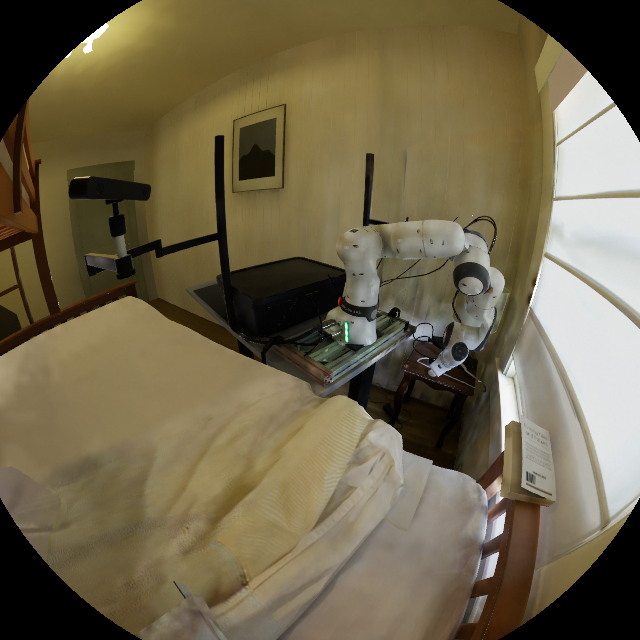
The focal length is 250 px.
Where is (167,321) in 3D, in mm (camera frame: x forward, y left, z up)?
(1028, 710, -7)

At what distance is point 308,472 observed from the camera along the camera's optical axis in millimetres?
452

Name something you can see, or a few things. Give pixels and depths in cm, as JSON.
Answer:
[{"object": "black storage container", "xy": [256, 286], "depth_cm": 97.1}, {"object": "bunk bed", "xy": [112, 295], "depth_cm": 123.7}, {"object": "white book", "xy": [525, 455], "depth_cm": 32.1}, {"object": "bedside table", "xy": [412, 371], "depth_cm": 125.8}]

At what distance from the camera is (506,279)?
1.147m

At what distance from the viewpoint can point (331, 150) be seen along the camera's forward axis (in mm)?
1370

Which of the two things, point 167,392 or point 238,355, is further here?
point 238,355

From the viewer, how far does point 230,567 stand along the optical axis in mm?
252

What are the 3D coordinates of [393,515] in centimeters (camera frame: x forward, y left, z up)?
(39.9, -15.3, -40.6)

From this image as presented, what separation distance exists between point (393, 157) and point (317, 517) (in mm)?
1620

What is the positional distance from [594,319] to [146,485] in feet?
3.351

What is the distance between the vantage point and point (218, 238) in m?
0.824

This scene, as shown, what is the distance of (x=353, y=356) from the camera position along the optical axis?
0.801 metres

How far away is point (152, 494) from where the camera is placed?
1.113 feet

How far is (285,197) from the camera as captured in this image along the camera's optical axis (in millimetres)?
1679

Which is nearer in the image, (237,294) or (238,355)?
(238,355)

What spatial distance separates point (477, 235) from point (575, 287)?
0.331 metres

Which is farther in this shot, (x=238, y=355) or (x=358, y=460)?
(x=238, y=355)

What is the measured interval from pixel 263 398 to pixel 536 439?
66.8cm
